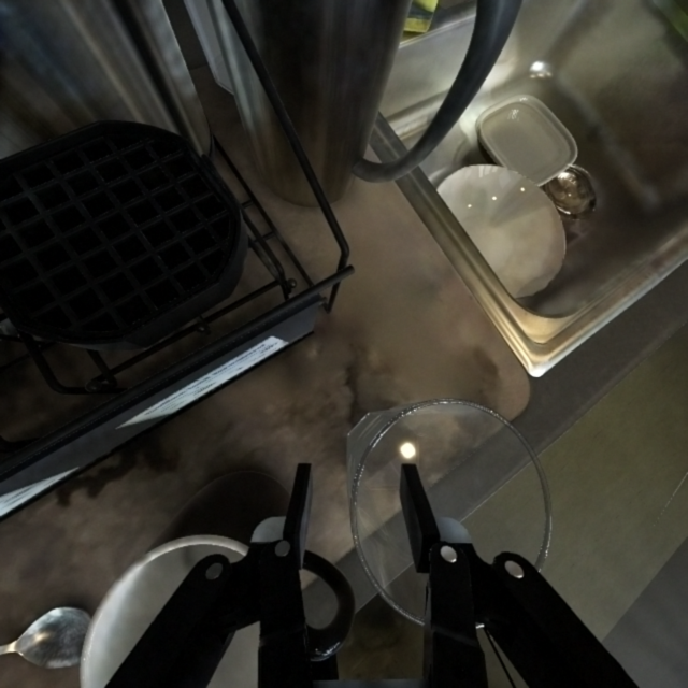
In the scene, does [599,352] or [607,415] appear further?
[607,415]

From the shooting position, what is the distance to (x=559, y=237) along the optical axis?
41.0 cm

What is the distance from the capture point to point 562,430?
0.861 ft

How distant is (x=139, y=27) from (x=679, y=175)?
0.74 m

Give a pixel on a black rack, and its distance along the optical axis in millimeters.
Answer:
[219, 367], 149 millimeters

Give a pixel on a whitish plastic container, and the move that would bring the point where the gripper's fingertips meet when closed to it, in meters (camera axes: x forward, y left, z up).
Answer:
(503, 131), offset (0.312, -0.260, 0.420)

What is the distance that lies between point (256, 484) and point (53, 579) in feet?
0.52

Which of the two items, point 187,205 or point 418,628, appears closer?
point 187,205

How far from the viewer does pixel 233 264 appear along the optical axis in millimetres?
132

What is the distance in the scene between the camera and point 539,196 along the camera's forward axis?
0.42 meters

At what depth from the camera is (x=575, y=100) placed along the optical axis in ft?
1.64

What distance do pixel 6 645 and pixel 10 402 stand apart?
0.511 feet

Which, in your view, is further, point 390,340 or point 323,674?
point 323,674

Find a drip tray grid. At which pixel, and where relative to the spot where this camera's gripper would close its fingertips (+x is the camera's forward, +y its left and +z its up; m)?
(46, 277), offset (-0.020, 0.137, 0.096)

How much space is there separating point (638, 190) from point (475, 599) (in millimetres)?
733

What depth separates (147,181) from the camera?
0.15 m

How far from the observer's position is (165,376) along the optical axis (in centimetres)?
12.0

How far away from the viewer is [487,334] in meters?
0.26

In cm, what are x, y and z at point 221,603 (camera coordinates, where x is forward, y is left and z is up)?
(8.2, 3.7, -7.9)

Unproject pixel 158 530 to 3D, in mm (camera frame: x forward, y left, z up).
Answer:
(201, 138, -138)
